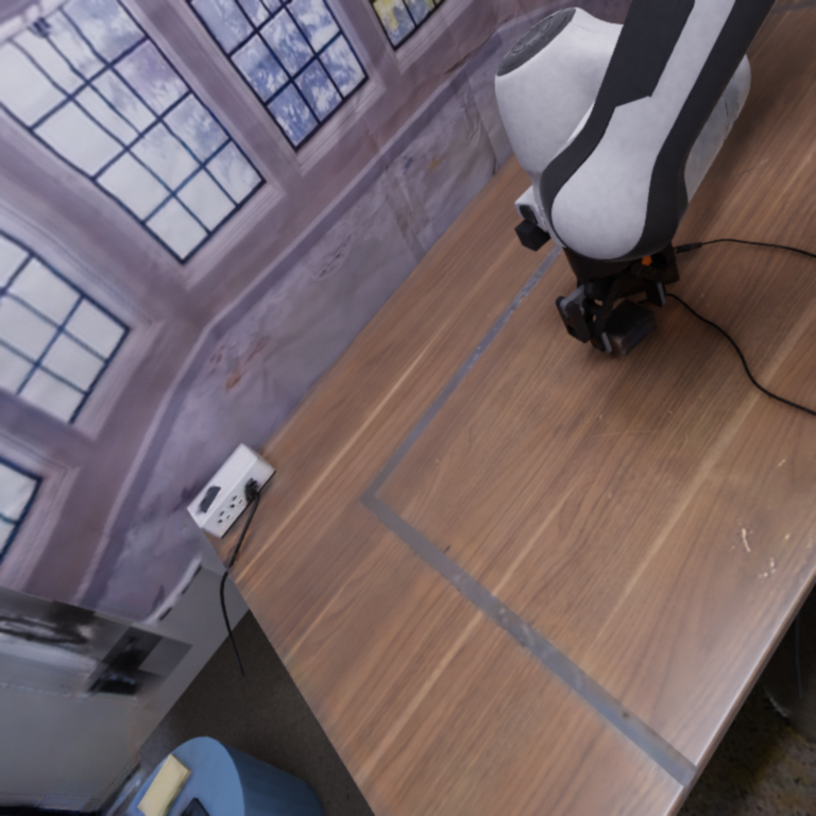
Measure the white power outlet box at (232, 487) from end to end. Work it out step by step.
True size ≈ 14.2 cm
Edge pixels: (200, 527), (260, 455)
Apparent size = sqrt((260 - 200)^2 + (527 - 455)^2) = 94 px
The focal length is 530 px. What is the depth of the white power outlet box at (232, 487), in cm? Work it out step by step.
Depth = focal length * true size / apparent size = 530 * 14.2 / 94 = 80.1 cm
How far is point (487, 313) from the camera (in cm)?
81.9
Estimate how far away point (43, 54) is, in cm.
58.4
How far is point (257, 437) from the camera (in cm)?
92.6
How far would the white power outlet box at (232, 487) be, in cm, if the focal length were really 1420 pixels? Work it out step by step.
Depth = focal length * true size / apparent size = 1420 * 14.2 / 94 = 214.5 cm
